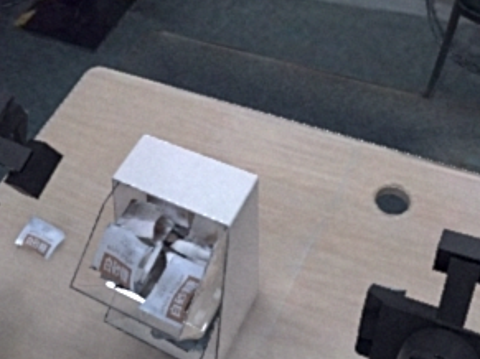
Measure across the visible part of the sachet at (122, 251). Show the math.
Actual span ≈ 5.1 cm
Edges: (110, 278), (132, 232)
Span in the image = √((132 − 110)² + (278 − 232)²) = 51 px
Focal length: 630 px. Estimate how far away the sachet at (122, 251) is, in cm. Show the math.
Distance from the camera = focal length × actual span / span in the image = 630 × 5.1 / 51 = 63.0 cm
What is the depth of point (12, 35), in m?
2.318
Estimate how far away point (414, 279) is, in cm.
80.4
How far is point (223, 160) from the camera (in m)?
0.954
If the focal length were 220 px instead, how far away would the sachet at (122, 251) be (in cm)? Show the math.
Distance from the camera = focal length × actual span / span in the image = 220 × 5.1 / 51 = 22.0 cm
